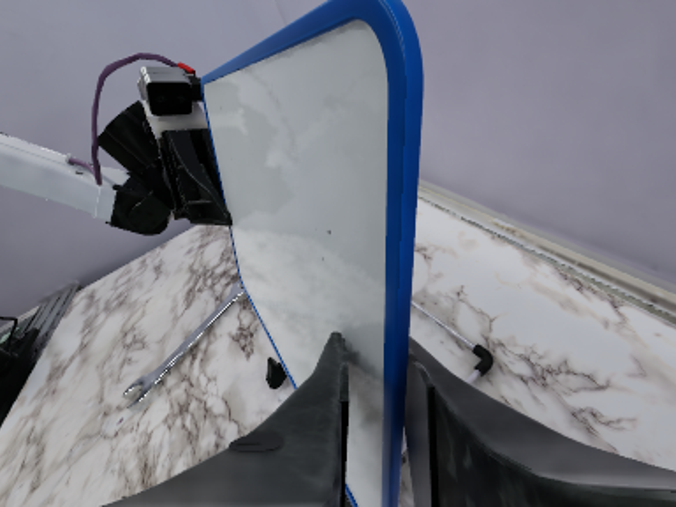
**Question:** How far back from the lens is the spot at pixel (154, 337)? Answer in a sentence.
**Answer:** It's 20.4 inches away.

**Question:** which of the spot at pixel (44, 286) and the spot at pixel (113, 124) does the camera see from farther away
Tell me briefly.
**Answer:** Farther: the spot at pixel (44, 286)

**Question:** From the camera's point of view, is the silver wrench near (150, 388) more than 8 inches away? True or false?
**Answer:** true

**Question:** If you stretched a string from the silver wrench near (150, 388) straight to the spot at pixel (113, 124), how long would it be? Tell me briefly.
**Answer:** Close to 12.6 inches.

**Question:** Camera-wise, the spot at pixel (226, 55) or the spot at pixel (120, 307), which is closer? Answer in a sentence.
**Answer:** That would be the spot at pixel (120, 307).

